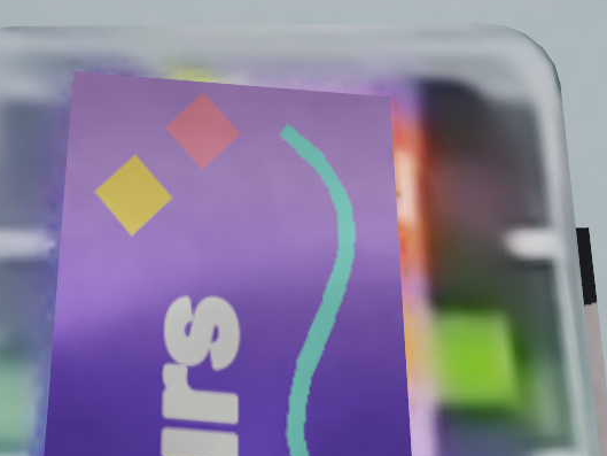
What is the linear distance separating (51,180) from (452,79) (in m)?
0.048

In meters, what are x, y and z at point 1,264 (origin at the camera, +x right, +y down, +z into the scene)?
(-0.033, 0.004, 0.129)

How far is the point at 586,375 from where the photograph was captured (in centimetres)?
12.3

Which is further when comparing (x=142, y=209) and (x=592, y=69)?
(x=592, y=69)

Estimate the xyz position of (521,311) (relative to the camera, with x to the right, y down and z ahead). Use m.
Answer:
(0.024, 0.009, 0.125)

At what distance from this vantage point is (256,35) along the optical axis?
0.141 m

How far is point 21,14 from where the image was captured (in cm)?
15.2

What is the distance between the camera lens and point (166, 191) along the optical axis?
0.434ft

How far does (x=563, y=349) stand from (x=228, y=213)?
40 millimetres

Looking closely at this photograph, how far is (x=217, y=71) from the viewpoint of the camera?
139 mm

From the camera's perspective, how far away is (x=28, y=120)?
0.137m

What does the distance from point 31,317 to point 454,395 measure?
46 millimetres

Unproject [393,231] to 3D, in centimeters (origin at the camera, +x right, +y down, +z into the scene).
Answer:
(1.0, 0.0, 12.9)

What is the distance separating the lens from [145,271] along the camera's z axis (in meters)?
0.128

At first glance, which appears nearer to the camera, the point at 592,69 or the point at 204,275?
the point at 204,275

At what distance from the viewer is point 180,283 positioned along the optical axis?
12.8cm

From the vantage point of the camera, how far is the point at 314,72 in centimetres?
13.8

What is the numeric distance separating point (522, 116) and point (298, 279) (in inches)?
1.31

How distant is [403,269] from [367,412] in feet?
0.055

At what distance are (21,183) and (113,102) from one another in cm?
1.4
